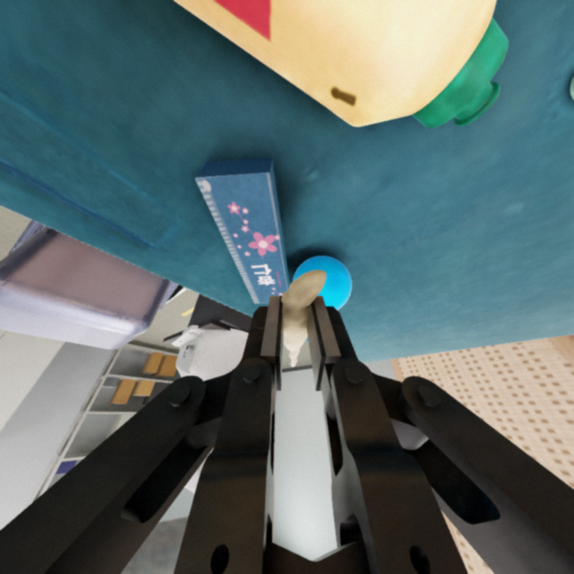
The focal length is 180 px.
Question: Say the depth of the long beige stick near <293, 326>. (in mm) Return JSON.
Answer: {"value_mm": 93}

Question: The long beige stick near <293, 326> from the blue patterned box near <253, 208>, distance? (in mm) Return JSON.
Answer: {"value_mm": 90}

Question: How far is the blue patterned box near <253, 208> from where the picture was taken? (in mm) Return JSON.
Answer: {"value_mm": 130}

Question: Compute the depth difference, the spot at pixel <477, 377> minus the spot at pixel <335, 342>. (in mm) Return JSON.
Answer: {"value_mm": 504}

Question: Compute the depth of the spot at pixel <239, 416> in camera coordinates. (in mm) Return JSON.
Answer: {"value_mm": 44}

